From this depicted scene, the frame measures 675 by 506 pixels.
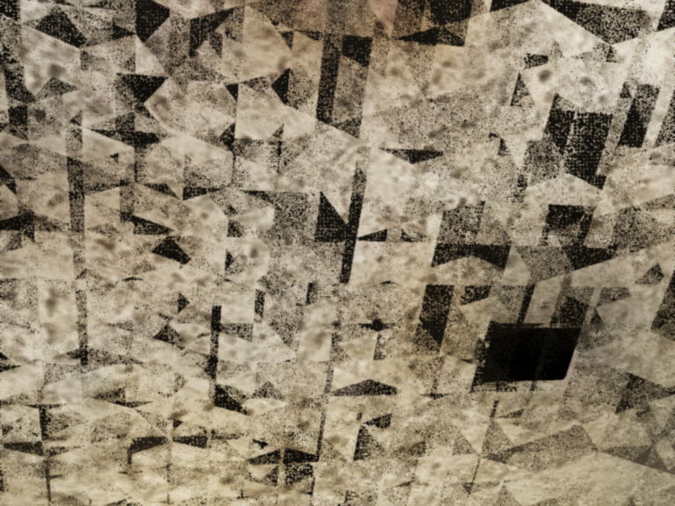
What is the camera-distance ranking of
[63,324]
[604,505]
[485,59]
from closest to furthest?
1. [485,59]
2. [63,324]
3. [604,505]

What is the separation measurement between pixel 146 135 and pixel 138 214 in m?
0.055

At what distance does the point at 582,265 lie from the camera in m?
0.405

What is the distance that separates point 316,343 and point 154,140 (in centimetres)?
17.2

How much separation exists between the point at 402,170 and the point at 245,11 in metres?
0.125

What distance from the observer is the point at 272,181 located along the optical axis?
0.360 meters

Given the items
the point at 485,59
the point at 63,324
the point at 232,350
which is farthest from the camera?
the point at 232,350

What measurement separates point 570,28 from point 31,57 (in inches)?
11.31

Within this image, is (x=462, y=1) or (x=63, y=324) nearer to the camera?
(x=462, y=1)

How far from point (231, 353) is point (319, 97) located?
177mm

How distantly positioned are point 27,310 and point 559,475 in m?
0.425

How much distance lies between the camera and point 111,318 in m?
0.379

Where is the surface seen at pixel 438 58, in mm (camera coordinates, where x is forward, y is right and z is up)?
(347, 56, 108)

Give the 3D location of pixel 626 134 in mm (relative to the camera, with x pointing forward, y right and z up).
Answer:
(369, 170, 70)

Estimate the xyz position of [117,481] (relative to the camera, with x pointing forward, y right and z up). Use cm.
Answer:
(43.5, -15.3, -15.9)

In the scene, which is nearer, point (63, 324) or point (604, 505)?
point (63, 324)

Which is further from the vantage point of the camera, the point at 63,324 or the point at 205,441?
the point at 205,441

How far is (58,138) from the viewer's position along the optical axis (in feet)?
1.073

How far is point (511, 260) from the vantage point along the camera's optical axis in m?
0.416

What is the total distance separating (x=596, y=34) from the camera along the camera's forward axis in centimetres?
33.8

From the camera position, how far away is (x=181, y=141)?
0.340m

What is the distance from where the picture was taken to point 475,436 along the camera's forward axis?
1.581 ft

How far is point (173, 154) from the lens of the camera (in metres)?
0.342
